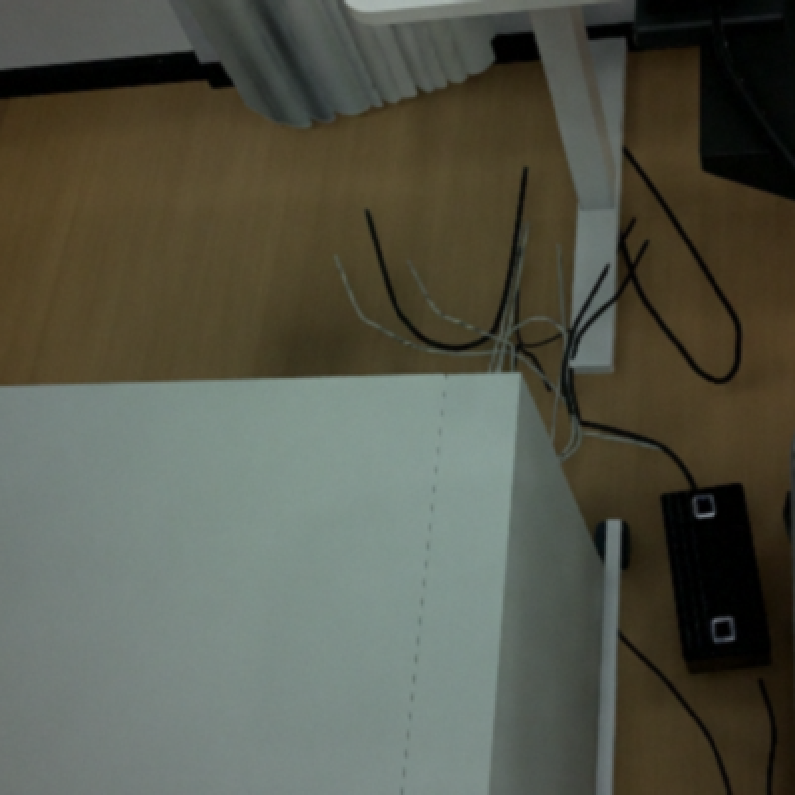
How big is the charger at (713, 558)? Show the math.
Actual size ≈ 22.2 cm
Opposite edges: (703, 487), (729, 669)
Apparent size = √((729 − 703)² + (669 − 487)²) = 184 px
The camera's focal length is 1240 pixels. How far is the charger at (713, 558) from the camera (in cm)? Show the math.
Depth = focal length × actual size ÷ apparent size = 1240 × 22.2 ÷ 184 = 149.6 cm
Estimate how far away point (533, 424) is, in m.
1.09
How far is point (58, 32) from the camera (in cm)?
210.7
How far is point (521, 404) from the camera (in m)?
1.04
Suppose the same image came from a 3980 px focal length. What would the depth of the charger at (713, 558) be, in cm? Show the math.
Depth = focal length × actual size ÷ apparent size = 3980 × 22.2 ÷ 184 = 480.2 cm
